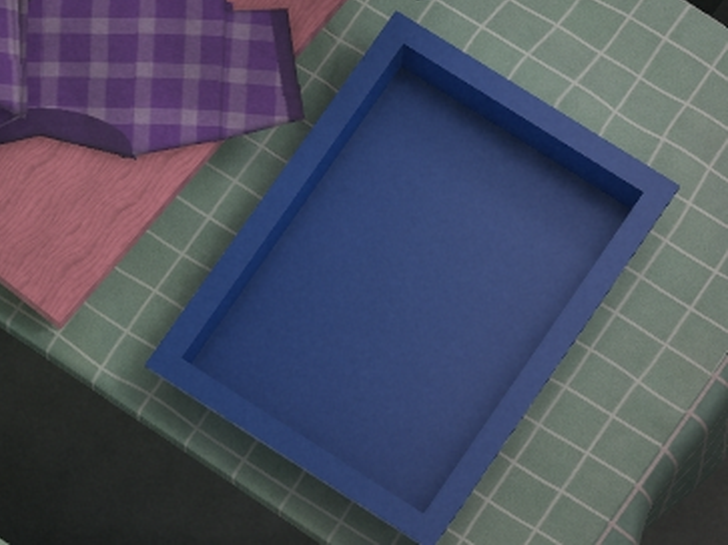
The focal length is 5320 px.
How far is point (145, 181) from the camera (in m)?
4.474
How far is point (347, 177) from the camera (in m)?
4.557
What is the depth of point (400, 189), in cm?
455.1
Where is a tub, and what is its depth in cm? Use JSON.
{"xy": [353, 253], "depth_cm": 453.3}
